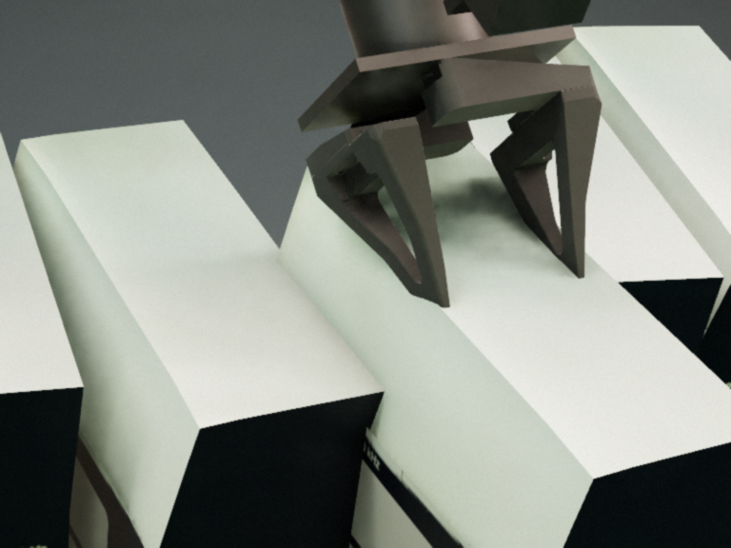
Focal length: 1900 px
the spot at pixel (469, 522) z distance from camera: 736 mm
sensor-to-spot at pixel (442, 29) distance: 769 mm
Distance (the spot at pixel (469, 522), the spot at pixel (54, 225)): 258 mm
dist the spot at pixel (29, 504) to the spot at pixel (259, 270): 144 mm
